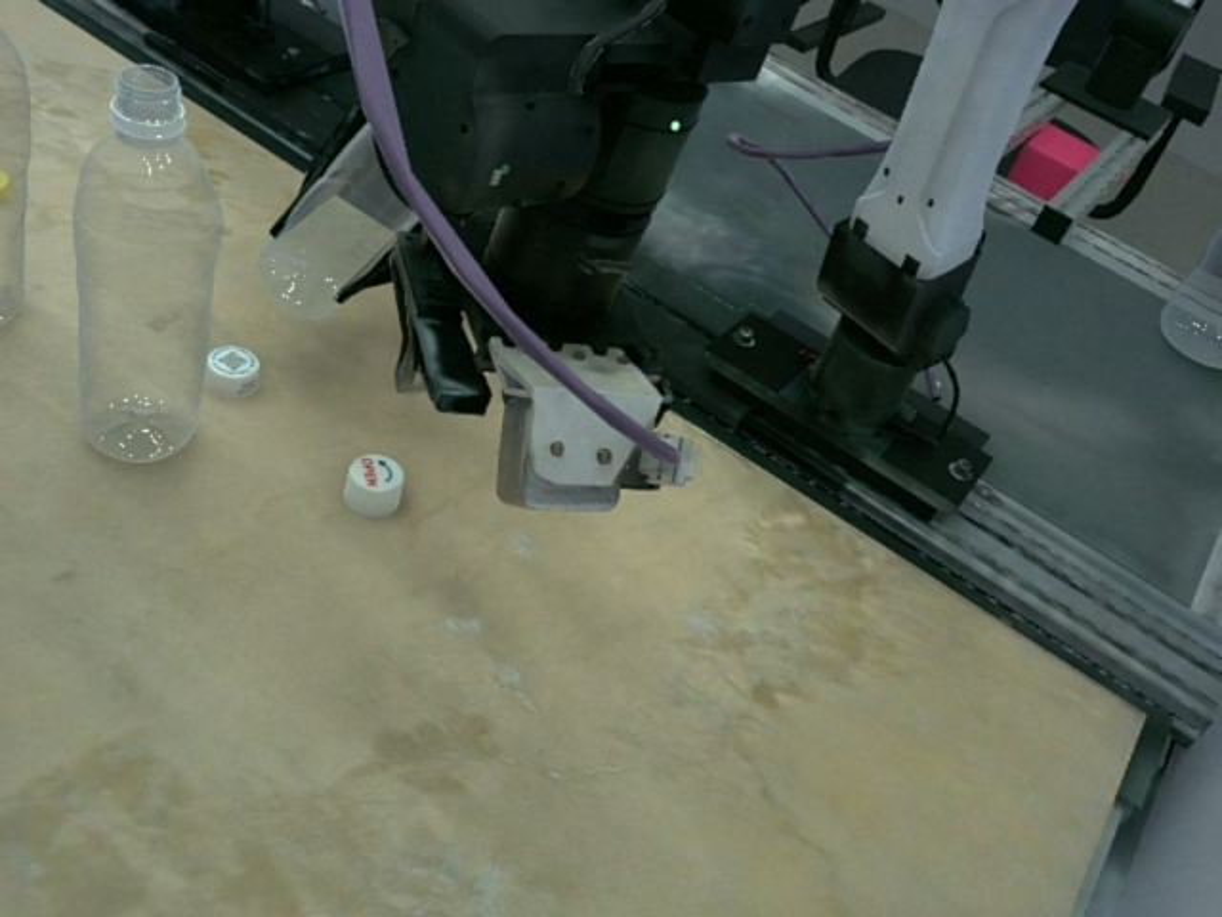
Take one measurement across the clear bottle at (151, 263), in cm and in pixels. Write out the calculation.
Physical size ~ 6.2 cm
Opposite edges: (76, 263), (215, 263)
Apparent size = 215 - 76 = 139 px
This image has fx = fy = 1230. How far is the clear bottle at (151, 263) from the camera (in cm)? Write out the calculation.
Depth = focal length * physical size / apparent size = 1230 * 6.2 / 139 = 54.9 cm
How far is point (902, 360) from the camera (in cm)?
76.9
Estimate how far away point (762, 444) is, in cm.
83.4
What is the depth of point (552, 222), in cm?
46.8
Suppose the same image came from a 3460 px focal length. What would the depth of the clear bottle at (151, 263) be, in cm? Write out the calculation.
Depth = focal length * physical size / apparent size = 3460 * 6.2 / 139 = 154.3 cm
